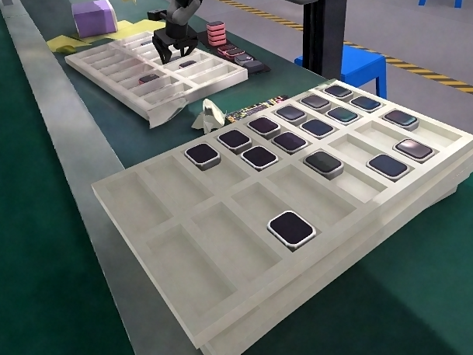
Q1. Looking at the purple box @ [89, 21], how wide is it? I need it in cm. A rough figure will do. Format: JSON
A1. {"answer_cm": 14}

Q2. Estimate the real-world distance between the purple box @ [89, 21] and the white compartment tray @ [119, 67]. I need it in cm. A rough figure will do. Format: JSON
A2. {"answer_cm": 38}

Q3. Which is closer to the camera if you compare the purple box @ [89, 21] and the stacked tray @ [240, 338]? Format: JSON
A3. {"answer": "stacked tray"}

